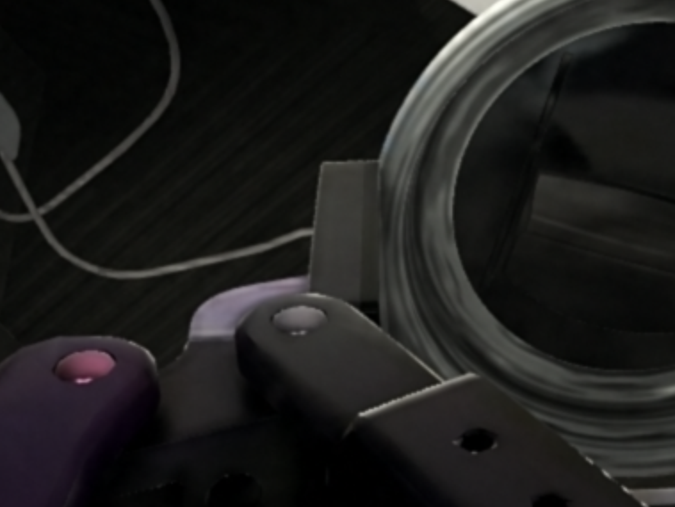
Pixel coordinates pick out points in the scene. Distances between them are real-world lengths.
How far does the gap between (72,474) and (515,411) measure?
34mm

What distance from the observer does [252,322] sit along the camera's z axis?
0.392 feet

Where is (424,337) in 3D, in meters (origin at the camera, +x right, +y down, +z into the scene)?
(0.011, 0.011, 0.167)

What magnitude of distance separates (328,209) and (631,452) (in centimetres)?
5.8

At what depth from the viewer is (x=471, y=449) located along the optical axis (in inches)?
3.75

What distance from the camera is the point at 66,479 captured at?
0.330ft

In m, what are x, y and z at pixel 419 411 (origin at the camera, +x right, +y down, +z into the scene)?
(0.006, 0.012, 0.097)

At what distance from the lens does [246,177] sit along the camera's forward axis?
1.257m

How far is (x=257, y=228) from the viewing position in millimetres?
1279

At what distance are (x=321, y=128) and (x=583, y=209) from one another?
105.5 cm

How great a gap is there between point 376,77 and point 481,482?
3.616 ft

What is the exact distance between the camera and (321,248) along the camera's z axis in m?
0.138

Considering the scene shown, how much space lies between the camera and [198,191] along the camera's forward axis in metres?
1.277

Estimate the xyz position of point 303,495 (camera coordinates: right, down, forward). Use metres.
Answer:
(-0.003, 0.022, 0.121)

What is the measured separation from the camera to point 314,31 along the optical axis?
1.173m

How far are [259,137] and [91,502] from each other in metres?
1.127

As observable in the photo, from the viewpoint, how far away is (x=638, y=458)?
174 millimetres
